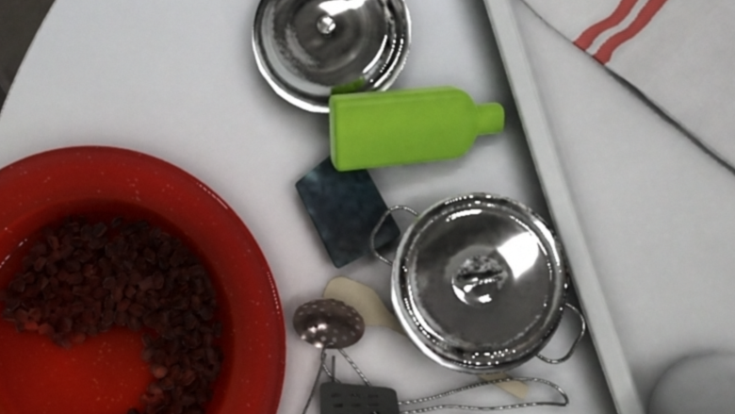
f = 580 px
Looking at the green bottle, how wide is it? Answer: 4.5 centimeters
how long is the thing, the green bottle Answer: 11.1 centimeters
